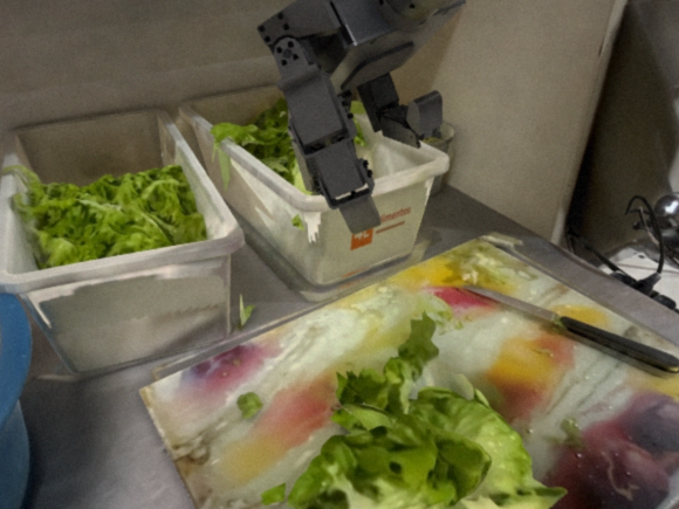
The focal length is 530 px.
Which has more distance from the camera: the green lettuce leaf at (418, 365) or the black handled knife at (523, 307)? -> The black handled knife
how far away is the black handled knife at (523, 307) from the green lettuce leaf at (418, 365)
(in centimetres) -> About 17.1 cm
Depth ordering question: the point at (343, 486) in front of the point at (226, 137) relative to the camera? Write 1 for yes and 0 for no. -> 1
In three-dimensional space, how far apart are the point at (347, 39) and the point at (226, 137) (centimetres)? -> About 26.2 cm
Quick one: the point at (234, 371) nearer the lens than the point at (347, 39)? Write 1 for yes and 0 for no. -> 0
What's the distance to the point at (175, 151) from the camera position (centimetres)? -> About 58.5 cm
Of the point at (436, 260) and the point at (93, 270), which has the smaller depth? -> The point at (93, 270)
how far apart the point at (175, 151) and the point at (93, 270)
(in centimetres) -> About 24.4 cm
